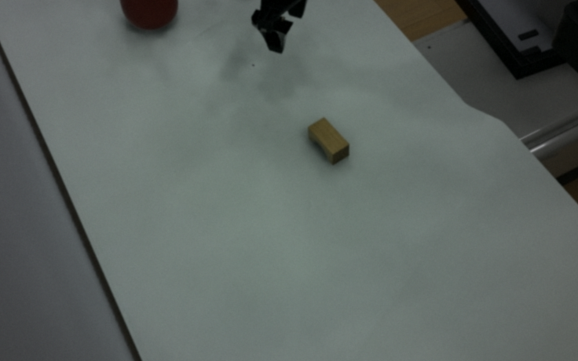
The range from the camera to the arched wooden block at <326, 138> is 95 centimetres.
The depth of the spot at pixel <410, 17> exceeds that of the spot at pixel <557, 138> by 73 centimetres.
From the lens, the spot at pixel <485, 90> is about 148 centimetres away.
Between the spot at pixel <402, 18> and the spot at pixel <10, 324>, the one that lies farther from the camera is the spot at pixel <402, 18>.
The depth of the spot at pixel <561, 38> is 89 centimetres.
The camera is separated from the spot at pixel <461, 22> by 163 centimetres.
